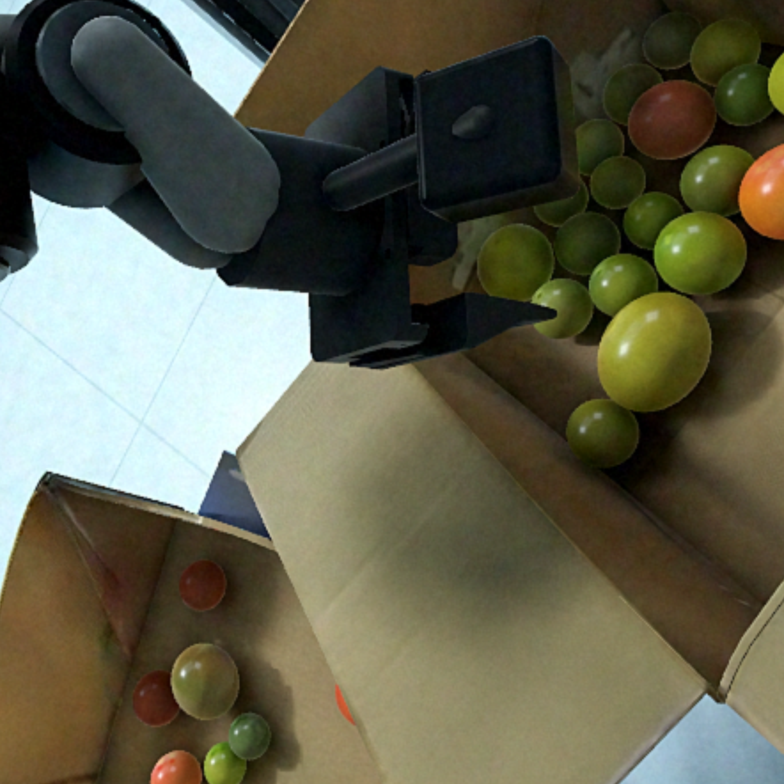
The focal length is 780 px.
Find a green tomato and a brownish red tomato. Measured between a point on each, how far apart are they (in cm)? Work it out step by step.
Green tomato: pixel (690, 265), depth ≈ 40.6 cm
Brownish red tomato: pixel (690, 107), depth ≈ 43.8 cm
Gap in the image plane ≈ 9.3 cm
Depth gap = 43.8 − 40.6 = 3.2 cm
Straight-line distance = √(gap in the image plane² + depth gap²) = √(9.3² + 3.2²) = 9.8 cm
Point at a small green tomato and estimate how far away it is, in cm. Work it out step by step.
Pixel: (595, 423)
Edge pixels: (566, 433), (638, 433)
Span in pixels = 638 − 566 = 72 px
True span ≈ 3.7 cm
Depth = focal length × true span / span in pixels = 780 × 3.7 / 72 = 40.1 cm
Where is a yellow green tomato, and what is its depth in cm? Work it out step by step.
Pixel: (648, 352)
Edge pixels: (654, 293), (654, 411)
Span in pixels = 411 − 293 = 118 px
True span ≈ 6.1 cm
Depth = focal length × true span / span in pixels = 780 × 6.1 / 118 = 40.3 cm
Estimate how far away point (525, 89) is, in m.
0.212
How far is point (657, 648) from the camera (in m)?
0.283
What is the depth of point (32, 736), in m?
0.650
